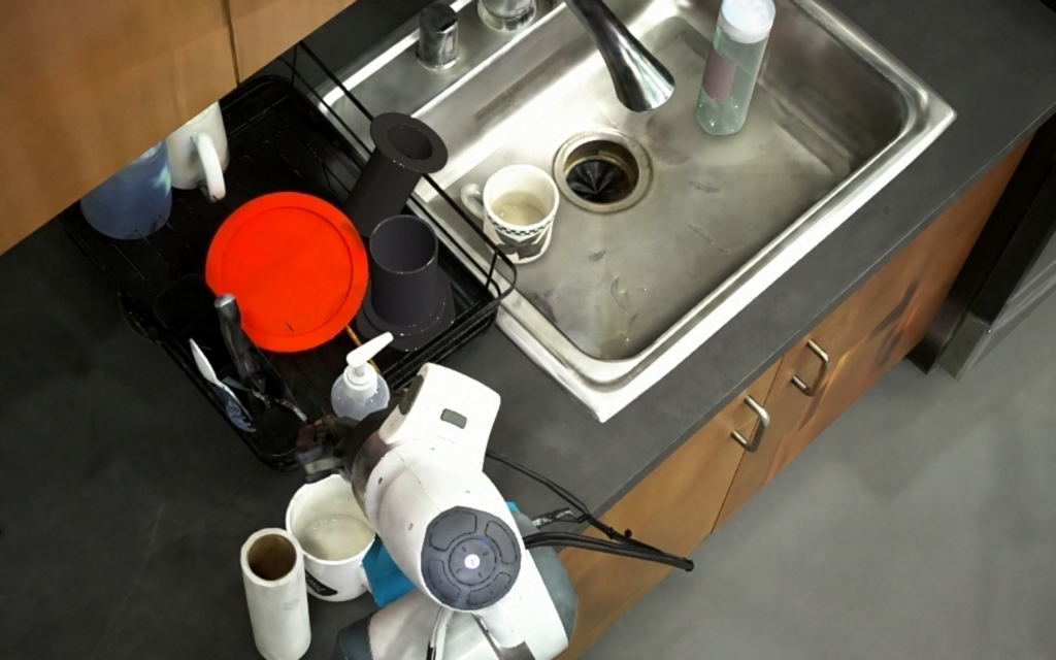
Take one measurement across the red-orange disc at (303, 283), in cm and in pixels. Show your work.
Physical span ~ 15.5 cm
Opposite edges: (241, 205), (340, 330)
Apparent span = sqrt((340 - 241)**2 + (330 - 205)**2) = 159 px
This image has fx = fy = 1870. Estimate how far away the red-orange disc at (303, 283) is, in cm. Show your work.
Depth = focal length * physical span / apparent span = 1870 * 15.5 / 159 = 182.3 cm
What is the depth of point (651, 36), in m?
2.22
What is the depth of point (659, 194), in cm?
213.2
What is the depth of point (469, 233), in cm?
208.6
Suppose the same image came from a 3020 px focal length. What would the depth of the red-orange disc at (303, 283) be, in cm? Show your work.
Depth = focal length * physical span / apparent span = 3020 * 15.5 / 159 = 294.4 cm
